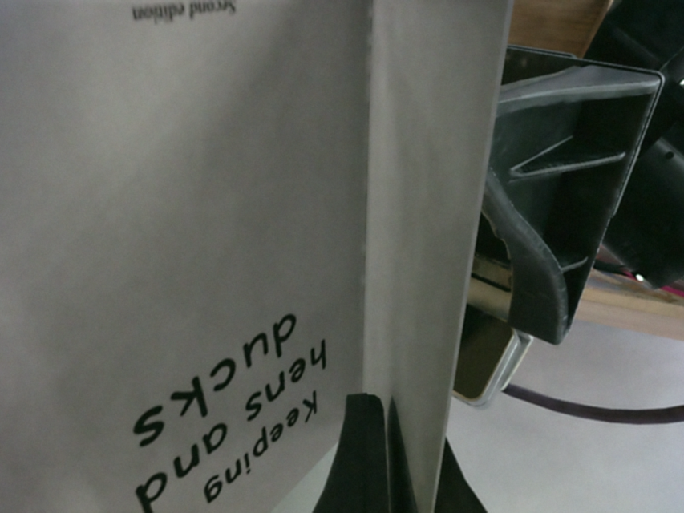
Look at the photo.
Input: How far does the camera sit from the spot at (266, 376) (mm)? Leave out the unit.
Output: 161
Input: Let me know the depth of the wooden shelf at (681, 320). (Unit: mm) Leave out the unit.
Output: 555
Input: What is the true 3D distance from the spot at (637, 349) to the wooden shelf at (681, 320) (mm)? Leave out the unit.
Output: 240
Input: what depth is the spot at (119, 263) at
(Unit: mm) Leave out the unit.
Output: 105
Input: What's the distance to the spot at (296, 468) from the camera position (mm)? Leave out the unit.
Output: 197
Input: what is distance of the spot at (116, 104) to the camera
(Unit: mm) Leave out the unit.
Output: 94
